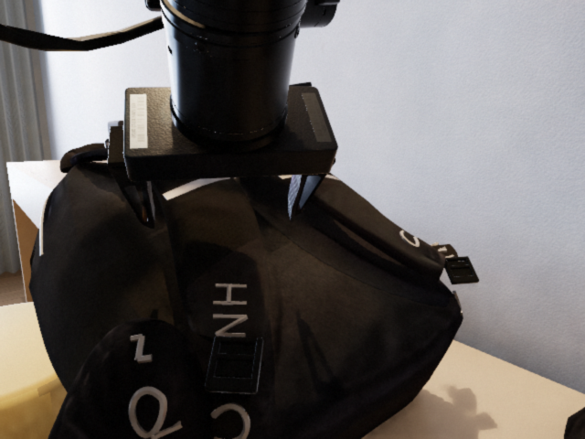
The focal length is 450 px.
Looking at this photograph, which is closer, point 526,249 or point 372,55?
point 526,249

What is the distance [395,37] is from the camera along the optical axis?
0.617 m

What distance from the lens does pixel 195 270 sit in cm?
27.4

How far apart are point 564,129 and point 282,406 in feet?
1.320

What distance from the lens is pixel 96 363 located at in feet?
0.736

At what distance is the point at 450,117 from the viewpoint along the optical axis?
564mm

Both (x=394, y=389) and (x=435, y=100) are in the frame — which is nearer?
(x=394, y=389)

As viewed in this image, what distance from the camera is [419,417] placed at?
44.3 cm

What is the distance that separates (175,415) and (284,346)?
0.320ft

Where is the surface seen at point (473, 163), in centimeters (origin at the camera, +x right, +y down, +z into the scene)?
(22.2, -6.9, 54.6)

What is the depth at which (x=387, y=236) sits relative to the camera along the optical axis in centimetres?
40.2

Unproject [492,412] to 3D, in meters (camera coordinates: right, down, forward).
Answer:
(0.201, 0.194, 0.448)

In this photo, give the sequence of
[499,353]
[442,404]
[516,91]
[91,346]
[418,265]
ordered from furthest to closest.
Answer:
[499,353] > [516,91] > [442,404] > [418,265] > [91,346]

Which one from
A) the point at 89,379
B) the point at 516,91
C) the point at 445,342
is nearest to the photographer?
the point at 89,379

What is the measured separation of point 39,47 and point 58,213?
0.336 metres

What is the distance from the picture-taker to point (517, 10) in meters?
0.482

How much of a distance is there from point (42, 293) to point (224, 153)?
0.296m

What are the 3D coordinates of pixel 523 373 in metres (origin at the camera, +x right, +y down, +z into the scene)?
(0.268, 0.179, 0.518)

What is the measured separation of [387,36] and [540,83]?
0.762 feet

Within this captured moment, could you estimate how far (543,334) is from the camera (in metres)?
0.505

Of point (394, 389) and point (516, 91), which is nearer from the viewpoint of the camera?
point (394, 389)

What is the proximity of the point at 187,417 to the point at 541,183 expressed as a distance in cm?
44.0

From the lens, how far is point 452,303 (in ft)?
1.337
